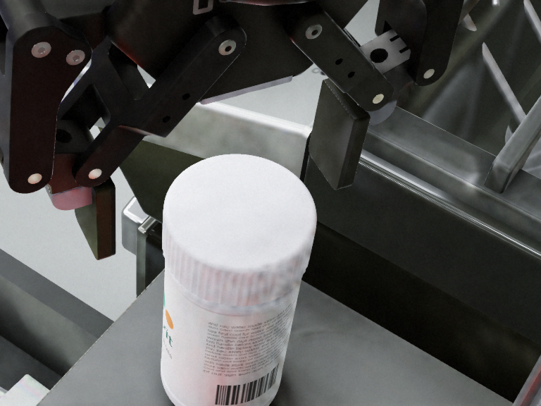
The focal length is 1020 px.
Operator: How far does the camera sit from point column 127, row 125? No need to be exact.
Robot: Roughly 0.28 metres.
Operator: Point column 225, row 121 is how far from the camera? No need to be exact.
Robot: Depth: 0.45 metres.
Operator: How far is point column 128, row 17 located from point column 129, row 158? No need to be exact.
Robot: Straight line: 0.26 metres.
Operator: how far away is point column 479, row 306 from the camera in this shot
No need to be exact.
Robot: That's 0.43 metres.
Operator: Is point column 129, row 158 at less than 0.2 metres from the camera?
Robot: No
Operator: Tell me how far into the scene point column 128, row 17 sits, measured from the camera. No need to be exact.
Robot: 0.26 metres.
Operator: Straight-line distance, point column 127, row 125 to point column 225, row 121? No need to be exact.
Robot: The distance is about 0.17 metres.
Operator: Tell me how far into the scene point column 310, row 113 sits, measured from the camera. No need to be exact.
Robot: 0.43 metres, roughly.
